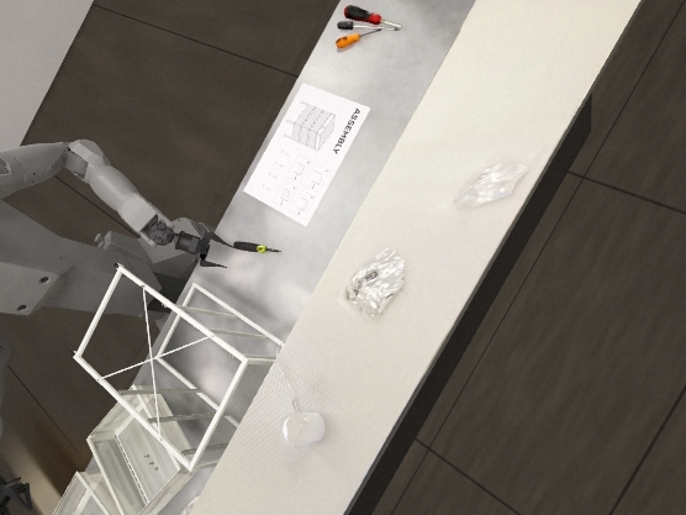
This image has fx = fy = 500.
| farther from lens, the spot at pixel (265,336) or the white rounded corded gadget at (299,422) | spot at pixel (265,336) |
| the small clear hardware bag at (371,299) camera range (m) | 1.0 |
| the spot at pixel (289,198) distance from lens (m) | 1.6 |
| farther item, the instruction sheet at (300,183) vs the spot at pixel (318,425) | instruction sheet at (300,183) |
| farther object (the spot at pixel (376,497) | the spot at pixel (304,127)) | spot at pixel (376,497) |
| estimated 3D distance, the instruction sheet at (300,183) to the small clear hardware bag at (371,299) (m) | 0.7 |
